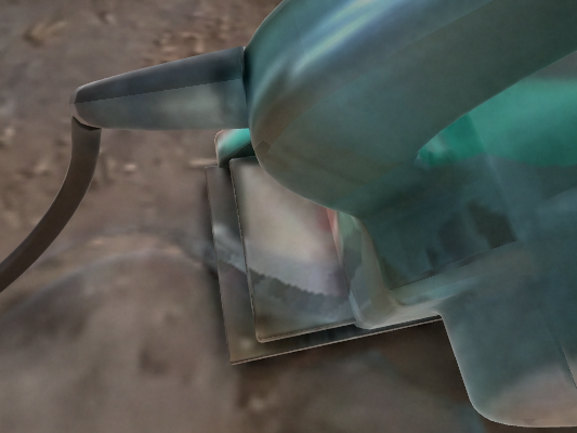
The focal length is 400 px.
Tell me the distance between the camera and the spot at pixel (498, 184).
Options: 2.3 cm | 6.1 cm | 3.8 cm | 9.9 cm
9.9 cm
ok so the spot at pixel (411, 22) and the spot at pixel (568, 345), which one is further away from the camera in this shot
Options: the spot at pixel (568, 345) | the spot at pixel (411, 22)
the spot at pixel (568, 345)
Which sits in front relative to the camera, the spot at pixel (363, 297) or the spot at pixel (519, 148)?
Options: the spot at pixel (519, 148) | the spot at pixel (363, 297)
the spot at pixel (519, 148)
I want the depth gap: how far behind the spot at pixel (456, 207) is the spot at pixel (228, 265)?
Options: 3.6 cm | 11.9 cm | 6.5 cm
6.5 cm
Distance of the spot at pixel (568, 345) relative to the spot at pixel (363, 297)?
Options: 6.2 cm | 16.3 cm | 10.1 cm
6.2 cm
